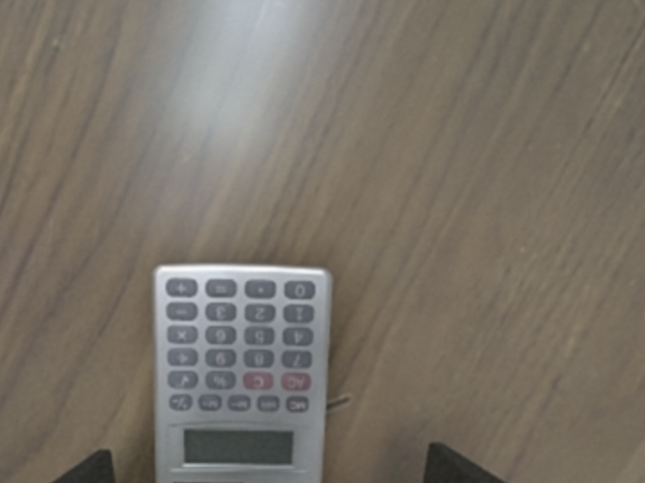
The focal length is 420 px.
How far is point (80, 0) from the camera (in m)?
0.124
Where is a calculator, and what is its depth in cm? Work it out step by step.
Position in the image: (254, 386)
Edges: (153, 386), (325, 386)
Size in pixels = 325 − 153 = 172 px
Physical size ≈ 5.6 cm
Depth = focal length × physical size ÷ size in pixels = 420 × 5.6 ÷ 172 = 13.7 cm
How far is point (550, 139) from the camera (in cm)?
13.2
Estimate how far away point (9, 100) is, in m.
0.128
